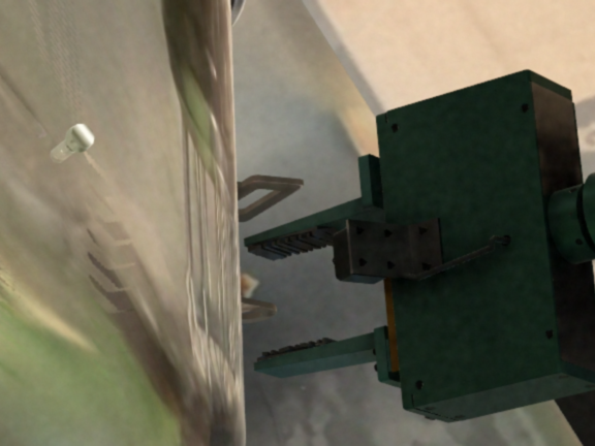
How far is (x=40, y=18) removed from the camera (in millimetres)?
1371

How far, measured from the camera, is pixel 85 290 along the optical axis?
1.349 meters

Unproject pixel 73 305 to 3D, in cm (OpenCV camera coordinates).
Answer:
(-9.6, 3.5, 134.3)

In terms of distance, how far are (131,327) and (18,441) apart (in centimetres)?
7.7

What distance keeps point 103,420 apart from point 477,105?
0.270 m

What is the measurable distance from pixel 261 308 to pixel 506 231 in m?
0.151

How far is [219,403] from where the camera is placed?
4.614 ft

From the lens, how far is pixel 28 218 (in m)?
1.343

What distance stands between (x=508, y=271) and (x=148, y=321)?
0.193 metres

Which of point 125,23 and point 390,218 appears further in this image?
point 390,218

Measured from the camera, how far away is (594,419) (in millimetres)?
2086

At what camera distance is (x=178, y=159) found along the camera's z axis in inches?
55.53

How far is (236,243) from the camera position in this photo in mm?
1469

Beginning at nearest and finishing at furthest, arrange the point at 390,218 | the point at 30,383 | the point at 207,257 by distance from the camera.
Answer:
1. the point at 30,383
2. the point at 207,257
3. the point at 390,218

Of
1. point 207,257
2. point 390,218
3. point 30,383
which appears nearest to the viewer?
point 30,383

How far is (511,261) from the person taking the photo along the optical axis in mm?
1467

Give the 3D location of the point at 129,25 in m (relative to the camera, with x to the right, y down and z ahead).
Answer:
(-0.076, -0.089, 1.402)

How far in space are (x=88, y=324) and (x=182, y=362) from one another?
0.186ft

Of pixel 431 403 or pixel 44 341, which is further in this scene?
pixel 431 403

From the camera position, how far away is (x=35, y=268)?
133.8 centimetres

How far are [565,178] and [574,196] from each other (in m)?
0.030

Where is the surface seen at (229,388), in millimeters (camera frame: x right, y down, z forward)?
(-31, 76, 1423)
